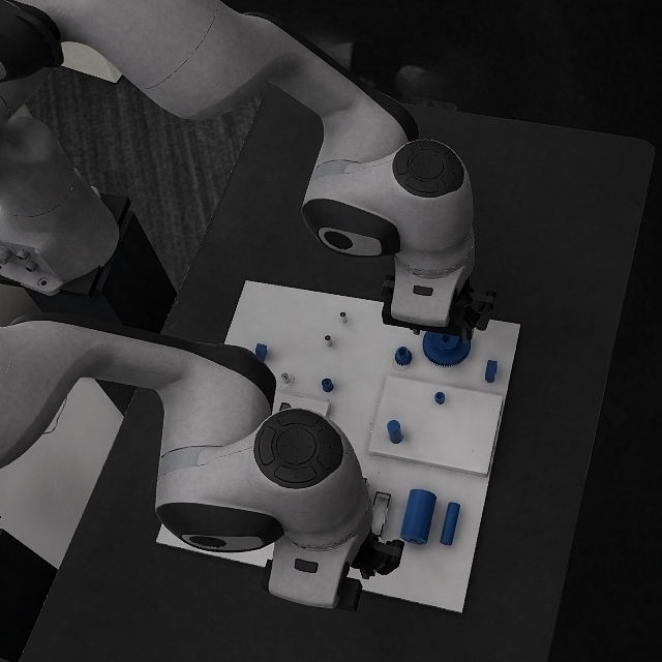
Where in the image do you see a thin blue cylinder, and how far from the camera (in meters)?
[451,514], 1.217 meters

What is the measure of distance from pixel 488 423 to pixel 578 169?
1.384 ft

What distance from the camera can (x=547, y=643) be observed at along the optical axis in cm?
115.2

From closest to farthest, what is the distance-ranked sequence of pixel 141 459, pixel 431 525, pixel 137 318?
pixel 431 525 < pixel 141 459 < pixel 137 318

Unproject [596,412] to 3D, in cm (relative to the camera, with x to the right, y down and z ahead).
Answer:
(33.0, 10.1, 127.6)

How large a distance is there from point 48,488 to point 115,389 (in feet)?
0.824

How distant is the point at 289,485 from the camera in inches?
31.86

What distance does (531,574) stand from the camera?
1.192 meters

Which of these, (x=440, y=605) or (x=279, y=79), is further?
(x=440, y=605)

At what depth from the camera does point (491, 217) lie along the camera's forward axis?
1.435 metres

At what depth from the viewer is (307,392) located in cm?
133.8

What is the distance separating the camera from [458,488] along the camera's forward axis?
1.247m

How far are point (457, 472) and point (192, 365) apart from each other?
0.481 meters

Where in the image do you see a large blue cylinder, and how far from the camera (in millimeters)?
(414, 523), 1200 millimeters

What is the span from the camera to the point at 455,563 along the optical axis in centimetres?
120.4

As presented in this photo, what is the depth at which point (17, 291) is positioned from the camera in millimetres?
2223

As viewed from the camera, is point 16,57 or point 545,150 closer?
point 16,57

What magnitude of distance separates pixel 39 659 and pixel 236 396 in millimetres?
541

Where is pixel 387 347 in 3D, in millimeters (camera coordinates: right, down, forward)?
(74, 21, 1353)
